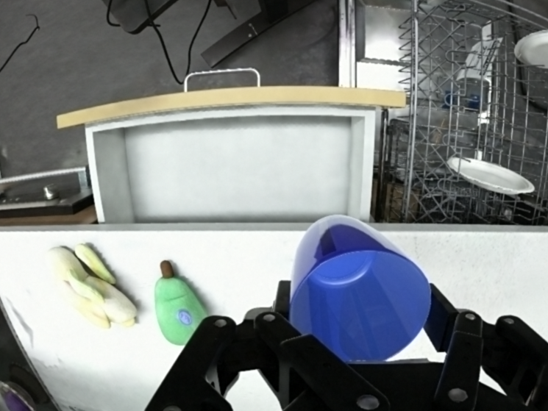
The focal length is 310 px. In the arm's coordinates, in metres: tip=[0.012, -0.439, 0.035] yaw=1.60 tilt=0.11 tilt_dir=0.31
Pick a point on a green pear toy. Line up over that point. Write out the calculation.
Green pear toy: pixel (181, 312)
Spot straight below the gripper: (344, 258)
Gap right in the image ≈ -0.156 m
Gap up in the image ≈ -0.108 m
Image right, in the arm's axes = (cos(yaw), sin(yaw)) = (cos(1.60), sin(1.60)) = (-0.029, 1.000)
Image up, in the arm's axes = (-sin(yaw), cos(yaw)) = (-1.000, -0.029)
Move = gap right × image right + gap up × image up = -0.156 × (-0.029, 1.000) + (-0.108) × (-1.000, -0.029) = (0.113, -0.153) m
New position = tip + move = (0.012, -0.439) + (0.113, -0.153) = (0.125, -0.592) m
Distance to move = √(0.113² + (-0.153)²) = 0.190 m
Already lined up (within 0.02 m)? 0.190 ≥ 0.02, so no
